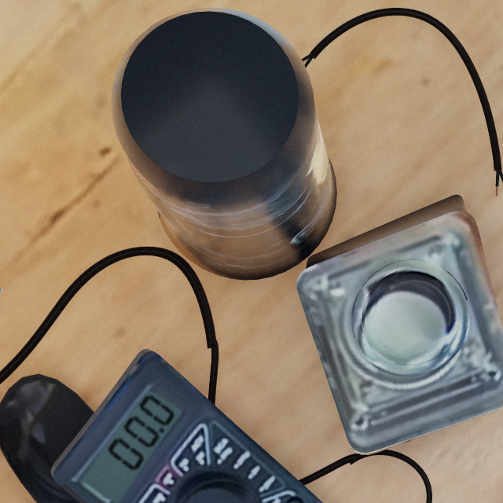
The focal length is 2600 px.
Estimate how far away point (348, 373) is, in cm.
100.9
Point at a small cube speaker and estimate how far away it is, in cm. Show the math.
Position in the image: (382, 352)
Endpoints: (319, 356), (495, 296)
Size in pixels = √((495 − 319)² + (356 − 296)²) = 186 px
Physical size ≈ 7.2 cm
Distance from the camera = focal length × physical size ÷ size in pixels = 2600 × 7.2 ÷ 186 = 100.6 cm
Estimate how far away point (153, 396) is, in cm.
102.2
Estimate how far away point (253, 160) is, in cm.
88.4
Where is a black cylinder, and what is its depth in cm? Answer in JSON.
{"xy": [210, 130], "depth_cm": 88.3}
